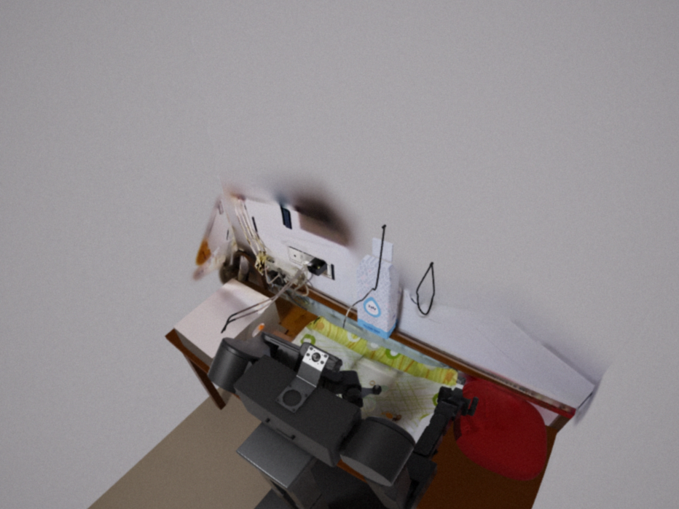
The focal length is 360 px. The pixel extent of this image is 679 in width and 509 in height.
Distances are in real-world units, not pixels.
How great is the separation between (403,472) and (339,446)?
0.185 metres

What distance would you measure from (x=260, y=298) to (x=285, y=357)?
1.820 feet

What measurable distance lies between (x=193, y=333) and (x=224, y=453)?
0.913m

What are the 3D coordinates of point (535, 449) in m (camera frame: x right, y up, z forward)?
(0.692, -0.691, 0.997)

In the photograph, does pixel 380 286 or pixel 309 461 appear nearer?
pixel 309 461

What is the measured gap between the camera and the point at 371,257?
1.305m

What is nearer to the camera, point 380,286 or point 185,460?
point 380,286

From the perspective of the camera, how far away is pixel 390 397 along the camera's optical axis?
1334 mm

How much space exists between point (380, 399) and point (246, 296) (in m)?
0.782

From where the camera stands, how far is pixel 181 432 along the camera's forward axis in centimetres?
193.8

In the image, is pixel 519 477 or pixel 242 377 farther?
pixel 519 477

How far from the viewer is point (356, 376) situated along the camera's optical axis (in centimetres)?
113.3

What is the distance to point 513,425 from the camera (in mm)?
1078

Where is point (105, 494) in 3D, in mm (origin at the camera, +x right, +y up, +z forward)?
(-1468, -1484, 1528)

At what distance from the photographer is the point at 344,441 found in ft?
2.093

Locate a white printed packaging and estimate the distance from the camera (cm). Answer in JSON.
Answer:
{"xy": [383, 317], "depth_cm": 137.8}

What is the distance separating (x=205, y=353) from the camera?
54.97 inches

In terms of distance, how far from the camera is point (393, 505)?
768 mm
